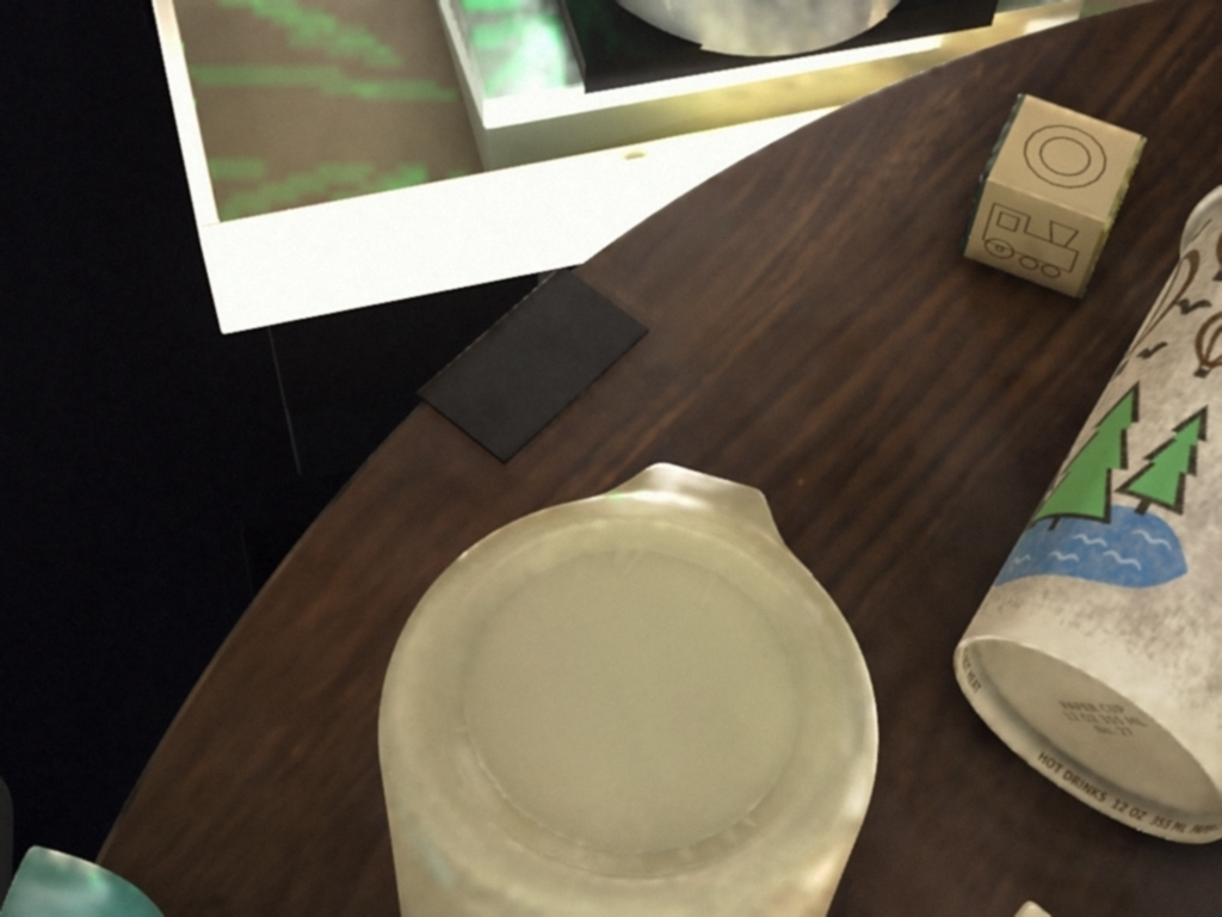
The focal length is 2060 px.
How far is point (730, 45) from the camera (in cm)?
79.8
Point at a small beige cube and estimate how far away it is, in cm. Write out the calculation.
Position in the image: (1011, 226)
Edge pixels: (1017, 275), (1081, 113)
Apparent size = sqrt((1081 - 1017)^2 + (275 - 113)^2) = 174 px
True size: about 4.0 cm
Depth = focal length * true size / apparent size = 2060 * 4.0 / 174 = 47.4 cm
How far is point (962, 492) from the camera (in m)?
0.460
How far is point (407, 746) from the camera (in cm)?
31.3
